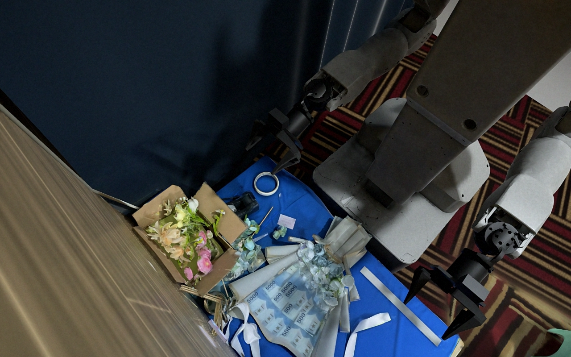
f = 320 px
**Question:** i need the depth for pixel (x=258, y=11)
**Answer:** 923 millimetres

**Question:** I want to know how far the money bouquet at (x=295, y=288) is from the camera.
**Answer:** 1004 millimetres

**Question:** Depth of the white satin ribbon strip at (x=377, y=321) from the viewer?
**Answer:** 1003 millimetres

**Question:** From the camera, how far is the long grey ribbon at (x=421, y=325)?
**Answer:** 1008 millimetres

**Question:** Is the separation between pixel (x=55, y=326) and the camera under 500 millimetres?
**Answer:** yes

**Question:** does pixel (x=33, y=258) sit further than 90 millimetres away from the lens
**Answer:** yes

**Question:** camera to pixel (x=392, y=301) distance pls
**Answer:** 1035 millimetres

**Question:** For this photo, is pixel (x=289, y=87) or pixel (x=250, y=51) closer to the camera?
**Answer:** pixel (x=250, y=51)

